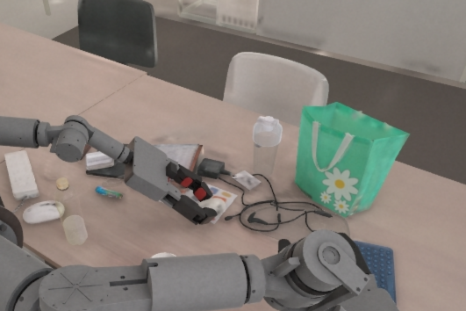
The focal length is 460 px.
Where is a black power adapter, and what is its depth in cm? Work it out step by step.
Pixel: (218, 166)
Endpoints: (198, 166), (231, 173)
Apparent span = sqrt((231 - 198)^2 + (173 - 166)^2) = 34 px
Real span ≈ 11.0 cm
Depth = focal length * real span / apparent span = 460 * 11.0 / 34 = 148.8 cm
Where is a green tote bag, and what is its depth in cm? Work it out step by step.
Pixel: (329, 171)
Endpoints: (315, 202), (361, 110)
Apparent span = sqrt((361 - 315)^2 + (202 - 110)^2) = 103 px
Real span ≈ 29.9 cm
Depth = focal length * real span / apparent span = 460 * 29.9 / 103 = 133.5 cm
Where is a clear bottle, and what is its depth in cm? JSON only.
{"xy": [75, 220], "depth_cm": 125.7}
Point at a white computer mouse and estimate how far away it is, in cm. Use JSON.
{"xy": [32, 215], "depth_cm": 138.6}
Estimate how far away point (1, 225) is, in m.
0.675
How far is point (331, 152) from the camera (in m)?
1.315
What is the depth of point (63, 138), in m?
1.102
